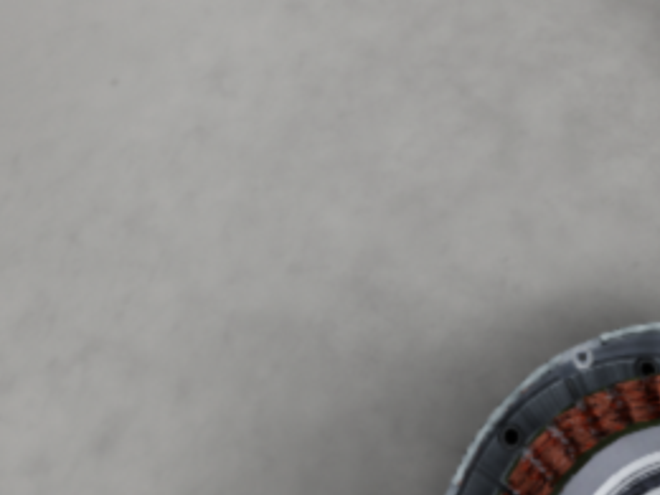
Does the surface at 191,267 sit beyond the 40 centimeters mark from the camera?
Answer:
No.
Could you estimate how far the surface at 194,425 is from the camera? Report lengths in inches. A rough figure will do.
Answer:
I'd say 8 inches.
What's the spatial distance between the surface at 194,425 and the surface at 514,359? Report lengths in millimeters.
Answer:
Best guess: 94 millimeters.
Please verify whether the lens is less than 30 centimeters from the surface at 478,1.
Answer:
Yes.
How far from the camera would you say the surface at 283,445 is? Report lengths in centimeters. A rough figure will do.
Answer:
Roughly 19 centimeters from the viewpoint.
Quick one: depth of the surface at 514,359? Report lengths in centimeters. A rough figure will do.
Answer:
Estimated at 17 centimeters.
